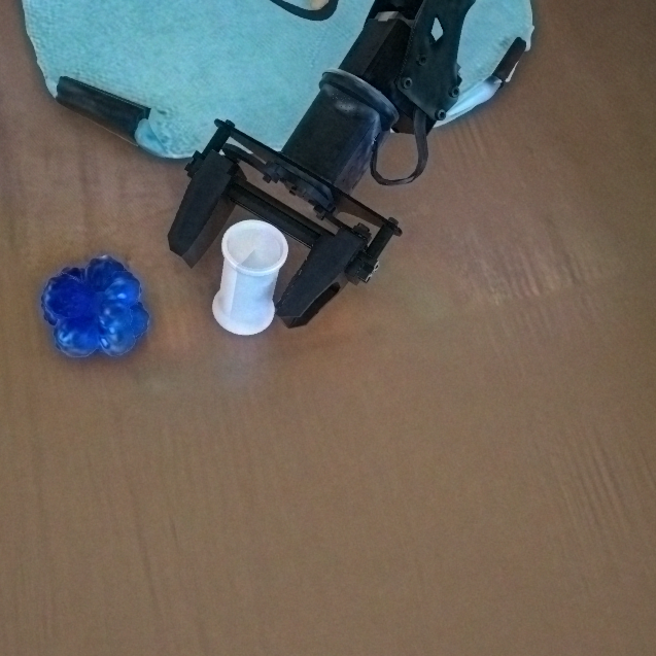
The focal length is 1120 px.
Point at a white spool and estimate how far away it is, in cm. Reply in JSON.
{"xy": [248, 243], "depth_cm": 49.3}
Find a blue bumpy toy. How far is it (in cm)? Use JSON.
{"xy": [111, 320], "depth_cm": 49.1}
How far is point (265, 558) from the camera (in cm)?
47.1
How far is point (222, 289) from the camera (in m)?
0.510
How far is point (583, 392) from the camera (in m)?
0.538
